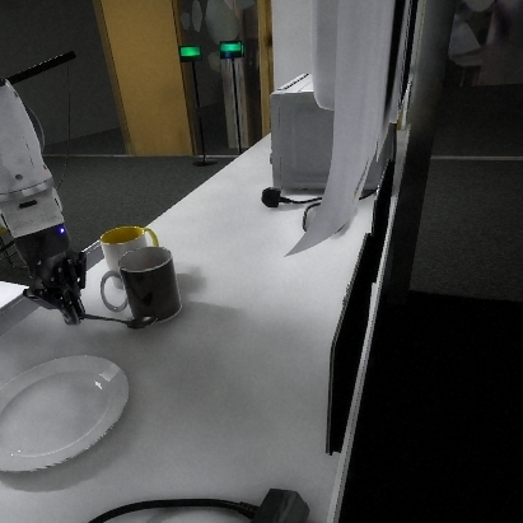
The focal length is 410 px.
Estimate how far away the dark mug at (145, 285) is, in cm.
66.6
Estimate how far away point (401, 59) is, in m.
0.524
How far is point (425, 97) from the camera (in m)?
1.657
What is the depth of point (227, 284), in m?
0.765
